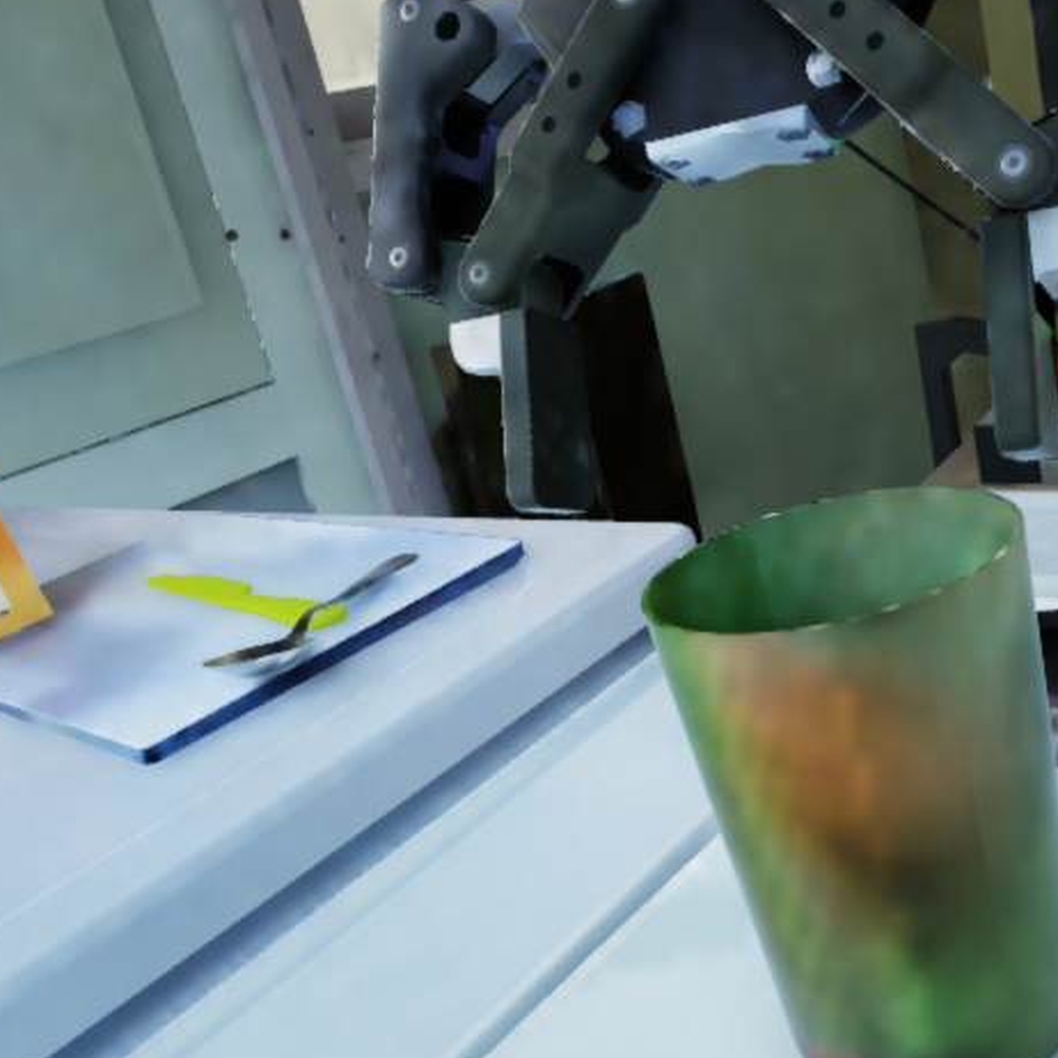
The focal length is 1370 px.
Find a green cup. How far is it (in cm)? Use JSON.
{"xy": [896, 727], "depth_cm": 21.9}
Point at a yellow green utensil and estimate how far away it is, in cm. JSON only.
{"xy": [271, 610], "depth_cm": 59.5}
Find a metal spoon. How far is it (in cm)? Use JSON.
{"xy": [259, 662], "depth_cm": 51.0}
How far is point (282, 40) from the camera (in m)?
1.456
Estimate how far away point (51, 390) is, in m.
1.302
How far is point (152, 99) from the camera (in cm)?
137.6
